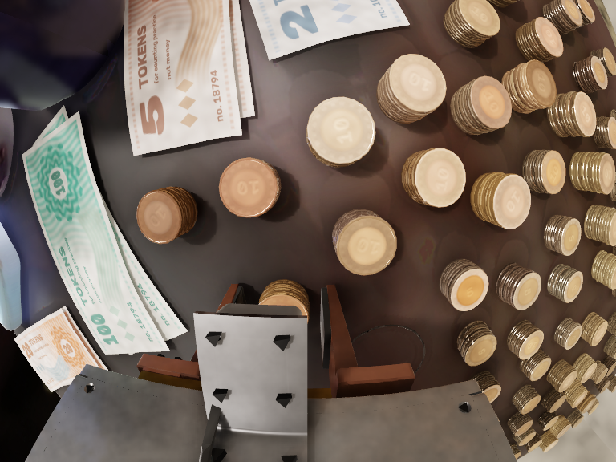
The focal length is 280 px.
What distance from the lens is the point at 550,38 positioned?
94 millimetres

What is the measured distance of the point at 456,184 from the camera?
0.116 metres

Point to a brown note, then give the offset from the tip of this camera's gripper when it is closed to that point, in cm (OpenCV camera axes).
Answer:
(195,57), offset (-4.5, -13.2, -3.2)

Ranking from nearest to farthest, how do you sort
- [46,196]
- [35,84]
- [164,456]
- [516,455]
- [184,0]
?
[164,456] < [35,84] < [184,0] < [46,196] < [516,455]

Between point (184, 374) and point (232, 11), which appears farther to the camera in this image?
point (232, 11)

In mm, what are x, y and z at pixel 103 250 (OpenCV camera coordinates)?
(-129, 12, 141)

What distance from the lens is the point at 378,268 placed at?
12.5 cm

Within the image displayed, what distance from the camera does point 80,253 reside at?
0.464 ft

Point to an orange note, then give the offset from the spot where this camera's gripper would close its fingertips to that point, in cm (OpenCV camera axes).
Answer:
(59, 355), offset (-21.6, 7.4, 1.5)

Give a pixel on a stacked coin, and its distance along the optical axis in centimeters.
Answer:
(377, 237), 12.1 centimeters

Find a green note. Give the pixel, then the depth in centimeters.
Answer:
(107, 289), 14.7 centimeters

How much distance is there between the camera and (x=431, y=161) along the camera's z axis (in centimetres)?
11.4

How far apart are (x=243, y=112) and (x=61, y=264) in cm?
16.8

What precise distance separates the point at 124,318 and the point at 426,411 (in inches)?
7.09

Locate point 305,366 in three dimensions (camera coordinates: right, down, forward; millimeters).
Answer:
(-1, 32, 60)

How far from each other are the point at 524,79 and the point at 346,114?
0.347 ft

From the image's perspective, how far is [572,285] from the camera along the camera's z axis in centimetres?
13.4

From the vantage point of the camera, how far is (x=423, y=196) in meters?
0.117

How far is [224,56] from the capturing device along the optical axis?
0.117 m

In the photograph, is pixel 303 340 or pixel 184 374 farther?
pixel 184 374

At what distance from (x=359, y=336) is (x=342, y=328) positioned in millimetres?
51
